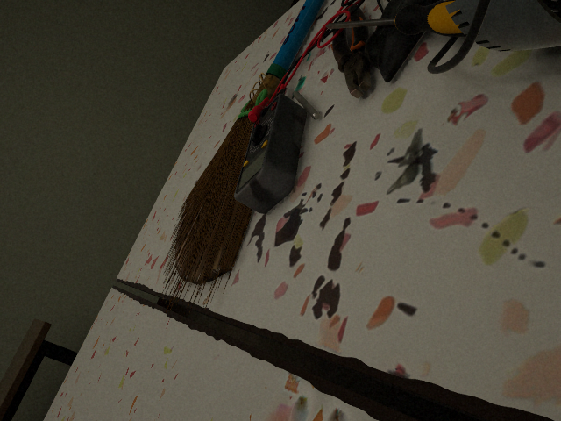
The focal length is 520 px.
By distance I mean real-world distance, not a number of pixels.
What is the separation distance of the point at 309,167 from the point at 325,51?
21.5 cm

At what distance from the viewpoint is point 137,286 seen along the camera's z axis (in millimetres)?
940

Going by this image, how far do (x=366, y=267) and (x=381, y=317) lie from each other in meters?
0.046

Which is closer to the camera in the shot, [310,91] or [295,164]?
[295,164]

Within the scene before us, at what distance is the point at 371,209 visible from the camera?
1.267ft

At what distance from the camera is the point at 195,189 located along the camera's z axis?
2.835ft

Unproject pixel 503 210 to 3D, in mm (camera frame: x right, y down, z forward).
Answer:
(118, 0, 274)

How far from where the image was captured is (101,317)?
108.5 cm

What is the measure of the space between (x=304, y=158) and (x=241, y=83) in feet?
1.715

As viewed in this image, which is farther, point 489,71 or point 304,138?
point 304,138

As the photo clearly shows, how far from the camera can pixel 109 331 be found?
0.950m

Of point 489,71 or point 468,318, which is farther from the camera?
point 489,71

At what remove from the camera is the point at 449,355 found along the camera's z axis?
0.258 metres

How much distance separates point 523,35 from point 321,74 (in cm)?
39.0

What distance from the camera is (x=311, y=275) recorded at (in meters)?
0.414

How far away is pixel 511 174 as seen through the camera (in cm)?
28.1

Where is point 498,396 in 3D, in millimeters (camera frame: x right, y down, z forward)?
(94, 80, 224)
